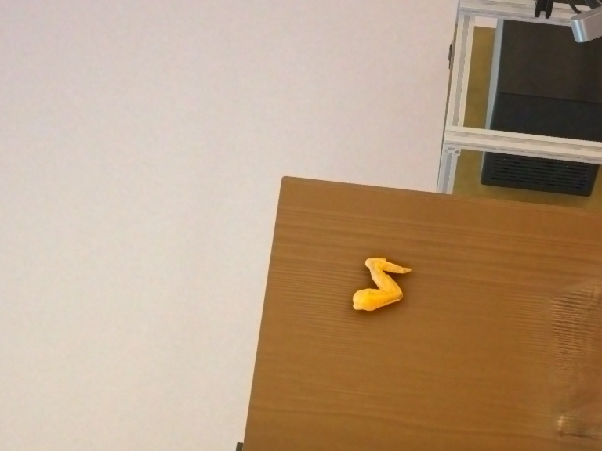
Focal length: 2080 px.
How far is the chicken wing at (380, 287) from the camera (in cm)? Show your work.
Actual span ≈ 5.8 cm
Endpoints: (373, 310), (389, 263)
Span in the image = √((389 - 373)² + (310 - 263)²) = 50 px
Depth = focal length × actual span / span in the image = 2080 × 5.8 / 50 = 241.3 cm
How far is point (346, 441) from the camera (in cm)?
225.5
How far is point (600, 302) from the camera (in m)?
2.313
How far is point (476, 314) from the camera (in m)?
2.310
